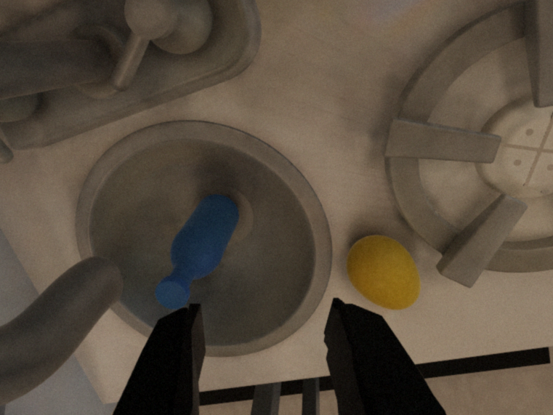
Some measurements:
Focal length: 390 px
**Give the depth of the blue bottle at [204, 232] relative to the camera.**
Looks like 22.5 cm.

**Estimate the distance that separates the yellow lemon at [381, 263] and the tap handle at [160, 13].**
It's about 14.5 cm.

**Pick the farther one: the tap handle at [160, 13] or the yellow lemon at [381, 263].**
The yellow lemon is the farther one.

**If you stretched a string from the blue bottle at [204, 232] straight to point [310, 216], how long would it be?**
That's roughly 6.3 cm.

